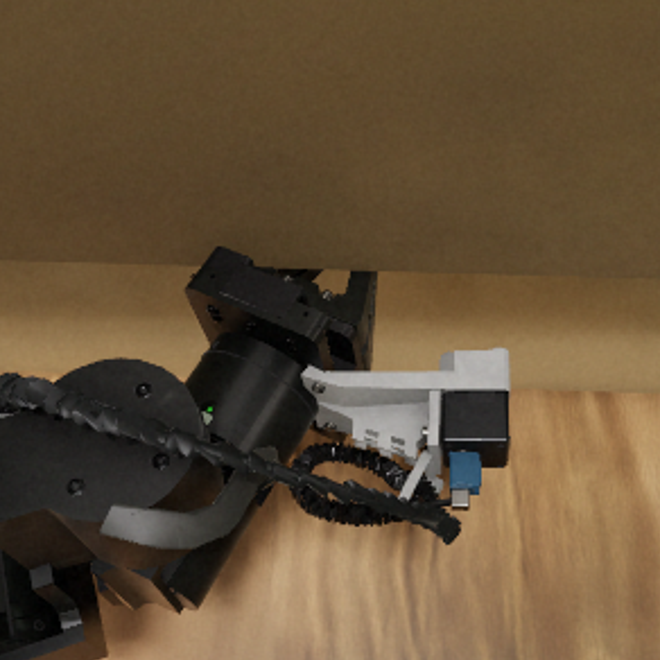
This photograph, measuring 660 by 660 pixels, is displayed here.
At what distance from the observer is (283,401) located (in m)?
0.398

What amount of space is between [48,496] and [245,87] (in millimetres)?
152

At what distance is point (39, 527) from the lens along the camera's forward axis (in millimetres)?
312

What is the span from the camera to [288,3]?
11.72 inches

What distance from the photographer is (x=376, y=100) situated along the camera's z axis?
0.334 m

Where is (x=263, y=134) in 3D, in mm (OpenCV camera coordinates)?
(-24, -74, 354)

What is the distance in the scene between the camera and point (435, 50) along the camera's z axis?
311 millimetres

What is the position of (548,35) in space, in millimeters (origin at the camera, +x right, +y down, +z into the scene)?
(73, -99, 302)

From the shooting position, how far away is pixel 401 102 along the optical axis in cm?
33.4

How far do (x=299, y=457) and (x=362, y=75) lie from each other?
18.1cm

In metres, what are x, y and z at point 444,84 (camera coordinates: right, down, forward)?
(0.041, -0.087, 0.325)

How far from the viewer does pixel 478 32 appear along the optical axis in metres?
0.303

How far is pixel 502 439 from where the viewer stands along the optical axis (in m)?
0.381

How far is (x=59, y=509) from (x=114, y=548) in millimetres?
32

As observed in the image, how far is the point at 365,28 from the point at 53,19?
99 mm

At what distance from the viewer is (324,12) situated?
11.81 inches

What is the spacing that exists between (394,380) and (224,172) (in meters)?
0.111
